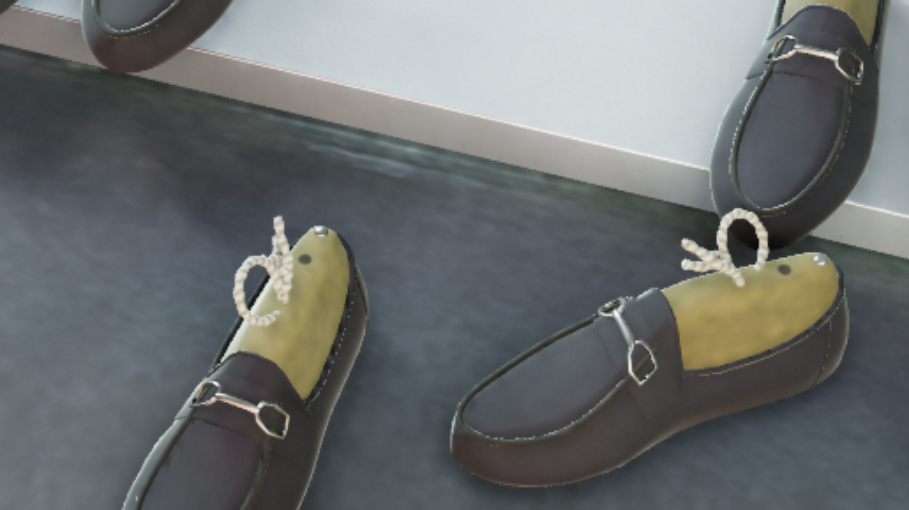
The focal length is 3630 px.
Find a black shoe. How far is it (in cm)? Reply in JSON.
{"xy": [290, 336], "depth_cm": 194.3}
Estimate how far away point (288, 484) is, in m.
1.94
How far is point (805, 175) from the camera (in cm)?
202.6
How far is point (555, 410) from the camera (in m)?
1.96
